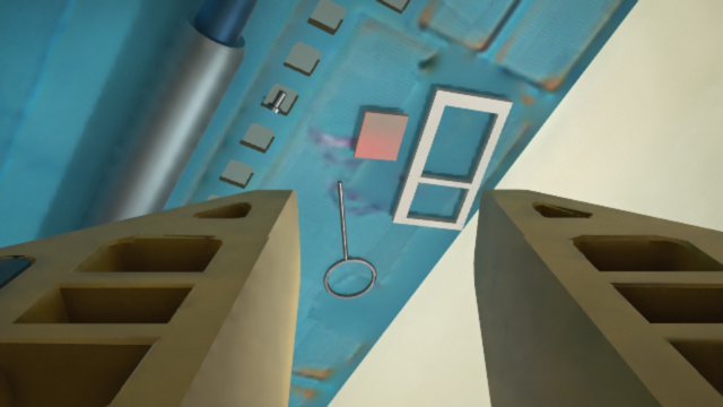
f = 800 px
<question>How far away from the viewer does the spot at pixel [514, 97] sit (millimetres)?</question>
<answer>149mm from the camera.</answer>
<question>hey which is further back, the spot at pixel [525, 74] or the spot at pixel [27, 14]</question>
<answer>I think the spot at pixel [525, 74].</answer>
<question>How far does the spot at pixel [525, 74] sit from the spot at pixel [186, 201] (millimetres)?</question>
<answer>Estimated: 67mm.</answer>
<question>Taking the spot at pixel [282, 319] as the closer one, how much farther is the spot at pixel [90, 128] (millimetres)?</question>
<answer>Roughly 48mm farther from the camera.</answer>
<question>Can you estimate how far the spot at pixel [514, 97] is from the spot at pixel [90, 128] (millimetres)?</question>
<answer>Close to 76mm.</answer>
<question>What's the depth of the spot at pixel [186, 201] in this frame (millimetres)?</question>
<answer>About 149mm.</answer>
